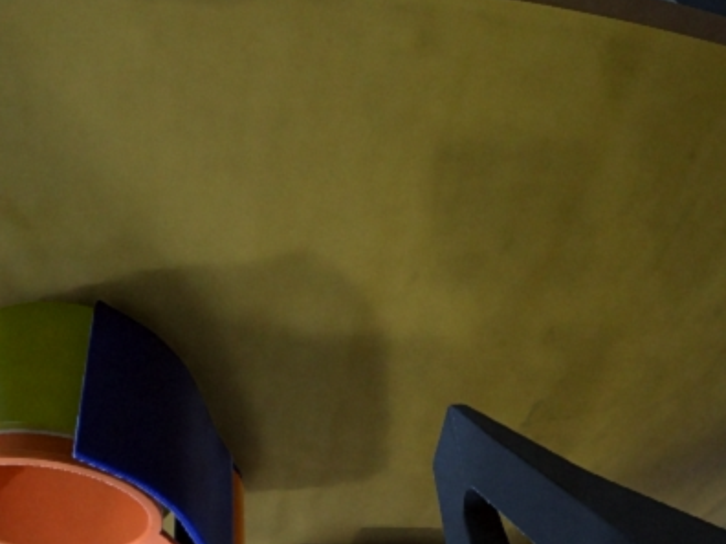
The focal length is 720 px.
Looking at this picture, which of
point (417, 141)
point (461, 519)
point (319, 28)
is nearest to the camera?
point (461, 519)

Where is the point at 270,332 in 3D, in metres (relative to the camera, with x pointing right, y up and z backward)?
(-0.032, -0.021, -0.248)

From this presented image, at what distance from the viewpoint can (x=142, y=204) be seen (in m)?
0.20

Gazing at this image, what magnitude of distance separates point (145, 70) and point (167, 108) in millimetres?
13

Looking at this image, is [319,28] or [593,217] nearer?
[319,28]

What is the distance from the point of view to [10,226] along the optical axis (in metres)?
0.20

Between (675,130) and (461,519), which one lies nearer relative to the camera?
(461,519)

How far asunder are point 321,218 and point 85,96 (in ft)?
0.25

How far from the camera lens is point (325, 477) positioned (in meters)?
0.33

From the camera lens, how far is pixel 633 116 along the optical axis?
20.0 cm

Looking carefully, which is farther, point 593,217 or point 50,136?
point 593,217

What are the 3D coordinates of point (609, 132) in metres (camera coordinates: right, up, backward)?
(0.073, 0.041, -0.203)

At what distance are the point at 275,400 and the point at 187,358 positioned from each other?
43 millimetres

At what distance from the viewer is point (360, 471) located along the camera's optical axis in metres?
0.33

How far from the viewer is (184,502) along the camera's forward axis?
8.46 inches

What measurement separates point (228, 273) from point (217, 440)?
0.291 feet

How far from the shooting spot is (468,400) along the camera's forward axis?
0.968 feet

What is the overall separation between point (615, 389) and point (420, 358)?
0.324 ft

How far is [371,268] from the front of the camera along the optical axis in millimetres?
231

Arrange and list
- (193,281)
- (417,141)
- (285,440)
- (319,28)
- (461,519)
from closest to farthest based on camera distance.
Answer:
(461,519), (319,28), (417,141), (193,281), (285,440)

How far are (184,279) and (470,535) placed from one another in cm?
14.4

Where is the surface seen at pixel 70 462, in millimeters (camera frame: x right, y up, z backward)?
(-83, -55, -189)

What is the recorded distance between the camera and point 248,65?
173 mm
